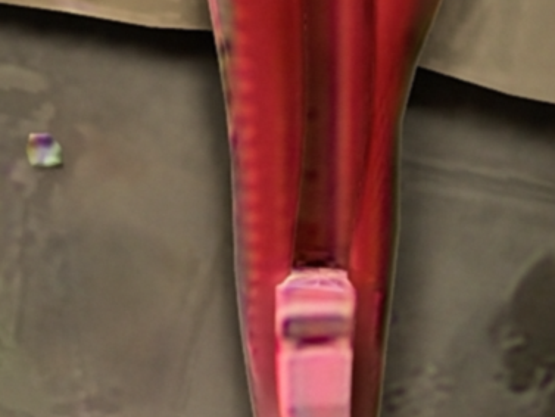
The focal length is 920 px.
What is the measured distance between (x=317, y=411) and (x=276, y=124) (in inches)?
2.42

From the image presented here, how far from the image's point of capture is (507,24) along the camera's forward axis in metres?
0.15

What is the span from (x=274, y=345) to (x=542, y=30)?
76 mm

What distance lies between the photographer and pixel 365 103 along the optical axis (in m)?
0.16

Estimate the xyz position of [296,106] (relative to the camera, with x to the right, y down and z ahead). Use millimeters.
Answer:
(3, -17, 150)

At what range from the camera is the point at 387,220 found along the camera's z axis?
161mm

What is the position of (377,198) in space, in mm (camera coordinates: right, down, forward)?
(17, -2, 159)

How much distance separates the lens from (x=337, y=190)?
6.50 inches

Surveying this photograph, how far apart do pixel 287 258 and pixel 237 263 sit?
0.033ft

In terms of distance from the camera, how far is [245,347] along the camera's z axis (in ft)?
0.59

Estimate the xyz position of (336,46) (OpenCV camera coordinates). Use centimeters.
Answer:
(1.0, -2.7, 15.1)

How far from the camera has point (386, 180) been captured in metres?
0.16

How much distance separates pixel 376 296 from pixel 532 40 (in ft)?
0.18

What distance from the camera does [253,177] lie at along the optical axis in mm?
158

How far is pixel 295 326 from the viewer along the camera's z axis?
0.17m

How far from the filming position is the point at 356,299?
168 mm

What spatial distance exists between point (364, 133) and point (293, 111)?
1.5 cm
